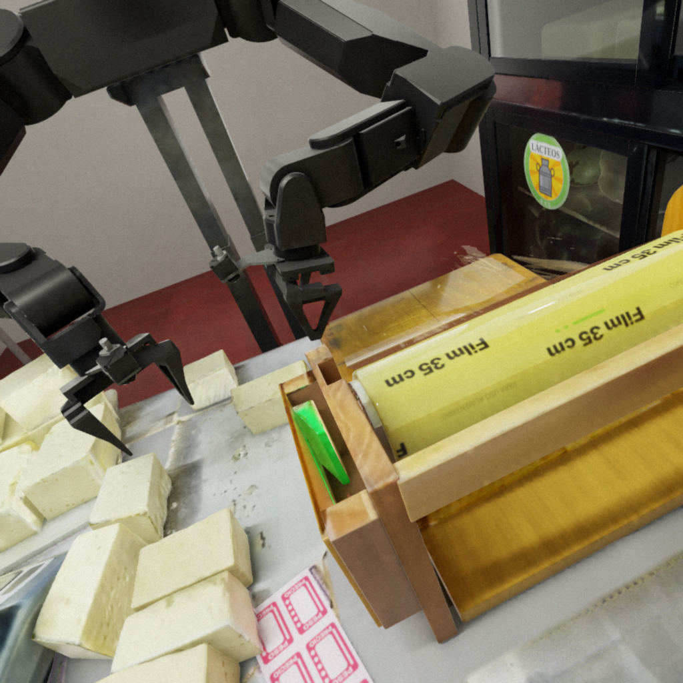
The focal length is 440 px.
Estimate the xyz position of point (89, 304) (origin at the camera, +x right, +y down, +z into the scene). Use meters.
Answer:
(-0.264, -0.039, 0.465)

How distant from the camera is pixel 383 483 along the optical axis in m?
0.248

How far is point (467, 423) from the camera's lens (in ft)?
1.146

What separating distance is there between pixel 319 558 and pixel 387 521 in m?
0.249

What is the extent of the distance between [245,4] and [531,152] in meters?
0.728

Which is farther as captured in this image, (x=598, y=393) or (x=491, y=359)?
(x=491, y=359)

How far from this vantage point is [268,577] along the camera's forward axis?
47.4 cm

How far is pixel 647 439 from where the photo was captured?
44.6 centimetres

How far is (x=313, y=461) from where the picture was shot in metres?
0.390

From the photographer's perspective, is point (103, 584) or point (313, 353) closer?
point (313, 353)

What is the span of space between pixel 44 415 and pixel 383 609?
607mm

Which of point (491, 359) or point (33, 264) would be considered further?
point (33, 264)

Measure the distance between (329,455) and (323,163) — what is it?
1.004 ft

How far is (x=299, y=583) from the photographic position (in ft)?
1.500

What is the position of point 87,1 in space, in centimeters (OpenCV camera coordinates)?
(-35.5, -47.7, 61.9)

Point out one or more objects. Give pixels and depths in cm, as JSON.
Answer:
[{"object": "pale yellow cheese block", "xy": [230, 627], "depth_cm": 38.4}, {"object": "bright green wedge", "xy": [310, 428], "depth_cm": 40.3}]

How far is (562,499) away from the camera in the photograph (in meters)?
0.424

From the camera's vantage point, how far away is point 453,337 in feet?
1.234
